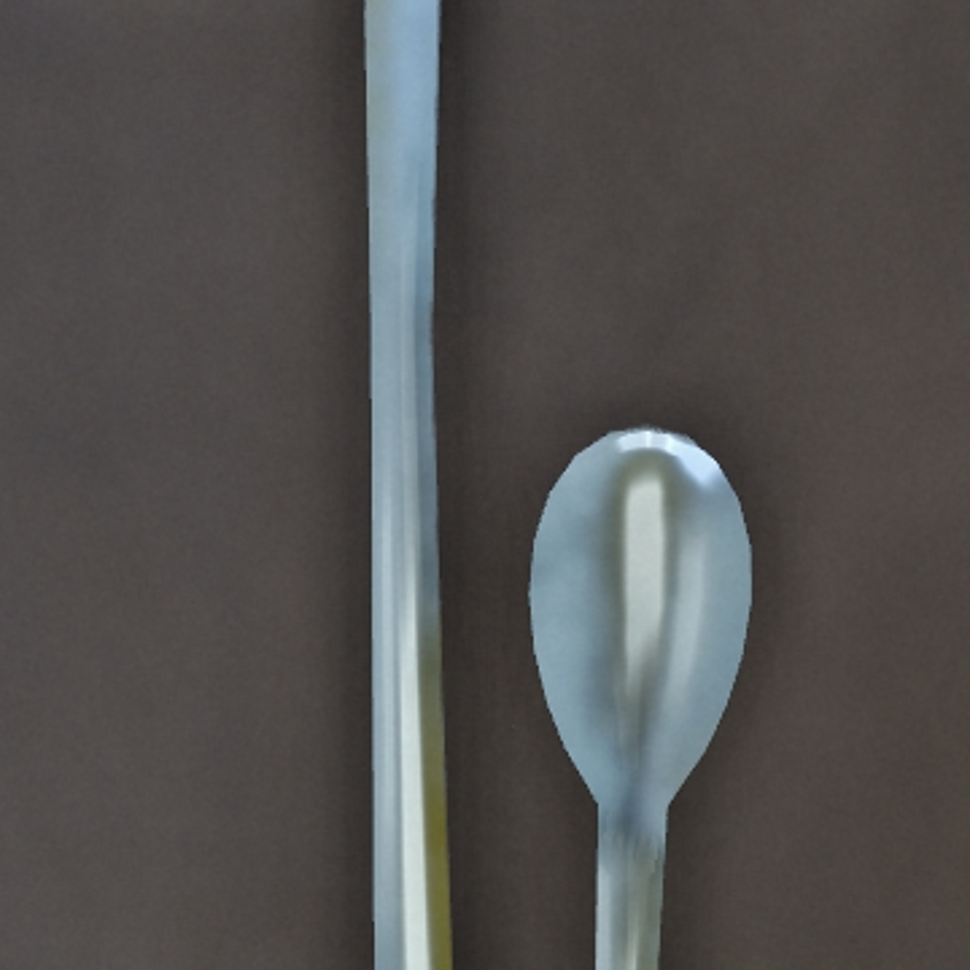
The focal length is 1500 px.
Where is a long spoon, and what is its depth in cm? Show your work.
Position in the image: (631, 677)
Endpoints: (547, 696), (730, 696)
Apparent span = 730 - 547 = 183 px
Real span ~ 1.2 cm
Distance from the camera = focal length * real span / apparent span = 1500 * 1.2 / 183 = 9.8 cm
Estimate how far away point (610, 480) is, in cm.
9.3
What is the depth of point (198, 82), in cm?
9.2
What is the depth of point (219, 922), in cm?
10.0
